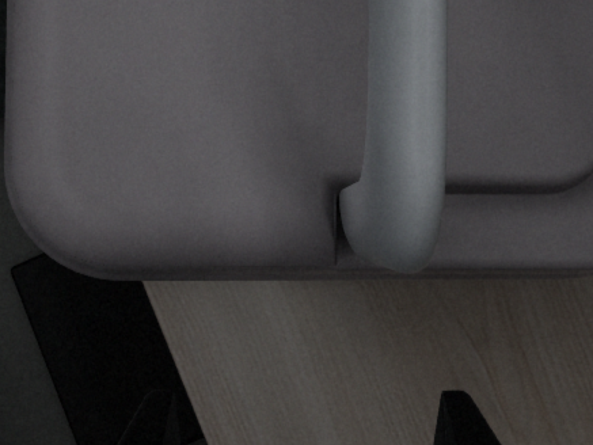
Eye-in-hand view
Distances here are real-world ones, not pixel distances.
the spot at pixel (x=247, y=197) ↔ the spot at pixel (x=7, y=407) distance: 29 in
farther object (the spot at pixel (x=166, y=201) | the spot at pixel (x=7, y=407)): The spot at pixel (x=7, y=407)
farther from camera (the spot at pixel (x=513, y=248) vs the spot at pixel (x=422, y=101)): The spot at pixel (x=513, y=248)
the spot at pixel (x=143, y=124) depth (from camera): 8 in
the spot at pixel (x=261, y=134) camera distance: 8 in
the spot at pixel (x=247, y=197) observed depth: 8 in
